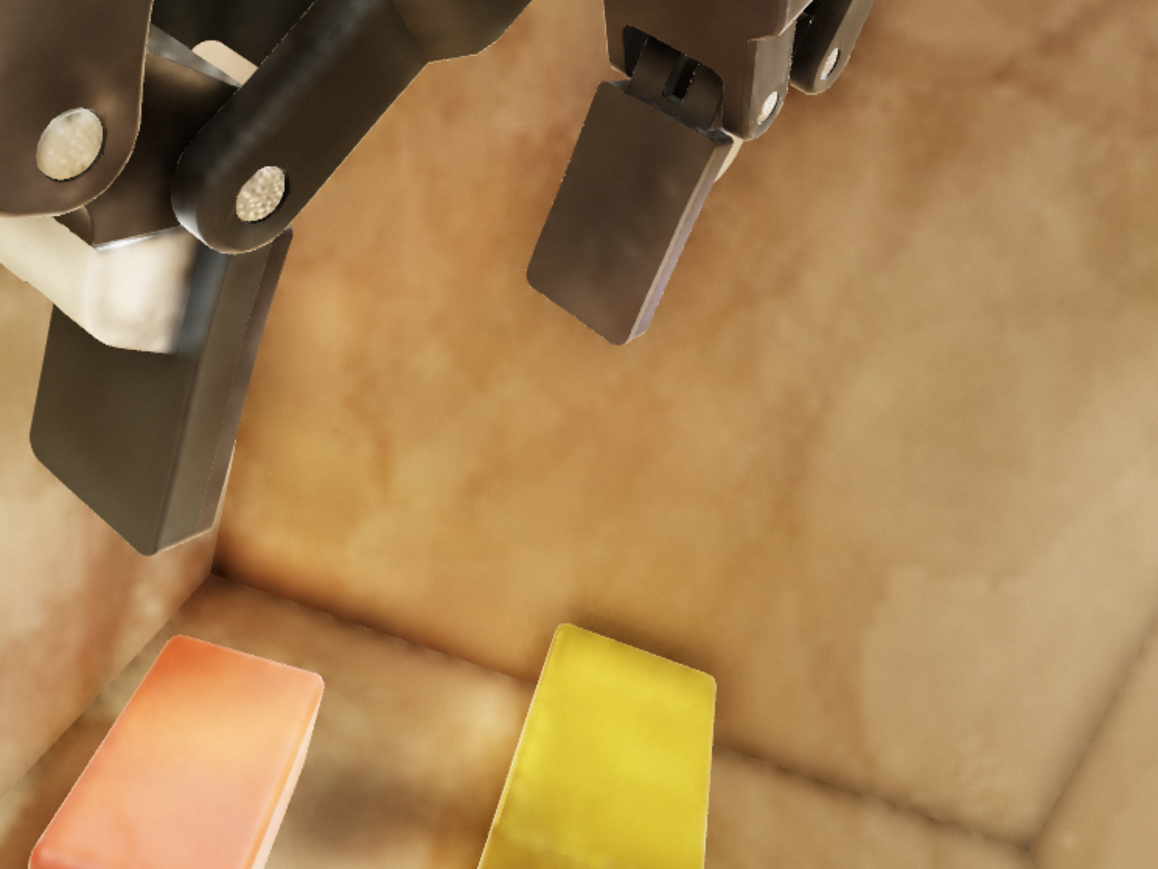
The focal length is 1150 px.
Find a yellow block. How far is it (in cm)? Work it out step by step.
Location: (611, 753)
Endpoints: (508, 776), (705, 842)
Size in the image = √((705 − 508)² + (842 − 776)²) = 208 px
Real size ≈ 3.5 cm
Depth = focal length × real size / size in the image = 1150 × 3.5 / 208 = 19.4 cm
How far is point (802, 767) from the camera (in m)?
0.254
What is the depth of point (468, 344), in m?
0.237
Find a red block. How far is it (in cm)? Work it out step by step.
Location: (126, 846)
Endpoints: (75, 783), (266, 857)
Size in the image = √((266 − 75)² + (857 − 783)²) = 205 px
Real size ≈ 3.1 cm
Depth = focal length × real size / size in the image = 1150 × 3.1 / 205 = 17.4 cm
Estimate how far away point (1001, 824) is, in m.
0.251
